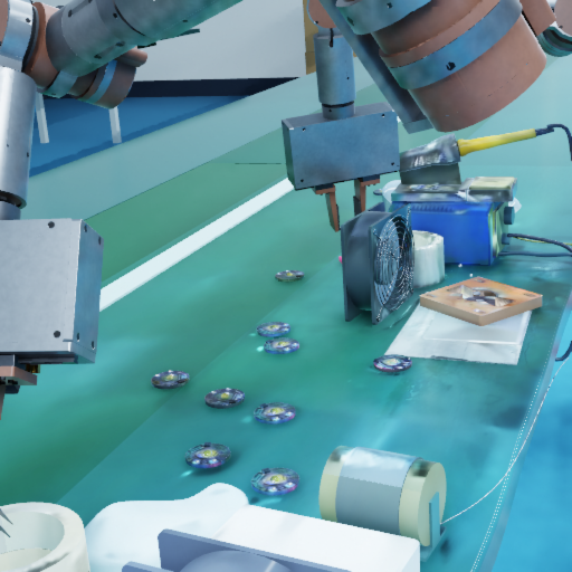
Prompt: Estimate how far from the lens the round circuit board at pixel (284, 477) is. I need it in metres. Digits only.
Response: 0.841

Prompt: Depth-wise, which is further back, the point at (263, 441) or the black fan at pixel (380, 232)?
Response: black fan at pixel (380, 232)

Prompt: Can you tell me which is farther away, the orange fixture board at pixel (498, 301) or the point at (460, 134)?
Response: point at (460, 134)

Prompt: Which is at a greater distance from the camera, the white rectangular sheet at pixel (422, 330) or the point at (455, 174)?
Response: point at (455, 174)

